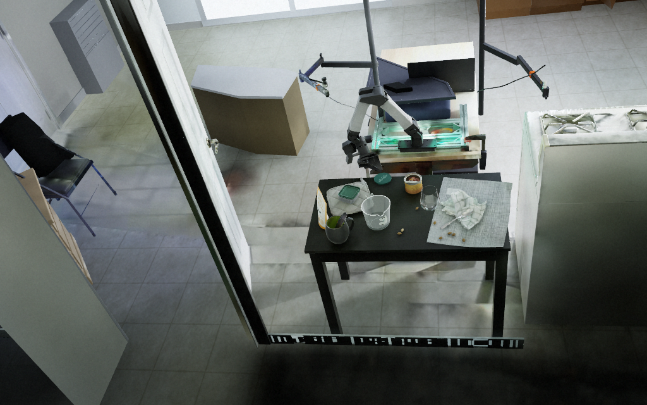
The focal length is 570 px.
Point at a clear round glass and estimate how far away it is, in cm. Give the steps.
Position in the image: (426, 200)
Edge pixels: (430, 185), (430, 210)
Apparent size = 210 - 185 = 25 px
Actual size ≈ 11.6 cm
Depth = focal length × actual size / apparent size = 570 × 11.6 / 25 = 264.5 cm
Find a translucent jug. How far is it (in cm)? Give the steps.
Position in the image: (380, 218)
Edge pixels: (374, 230), (376, 194)
Apparent size = √((376 - 374)² + (230 - 194)²) = 36 px
Actual size ≈ 16.3 cm
Depth = focal length × actual size / apparent size = 570 × 16.3 / 36 = 258.1 cm
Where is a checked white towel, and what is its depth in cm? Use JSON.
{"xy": [457, 199], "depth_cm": 259.0}
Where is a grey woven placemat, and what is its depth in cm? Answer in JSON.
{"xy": [499, 209], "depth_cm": 257.5}
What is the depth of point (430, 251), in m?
2.478
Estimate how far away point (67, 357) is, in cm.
280.2
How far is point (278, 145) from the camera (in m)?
4.371
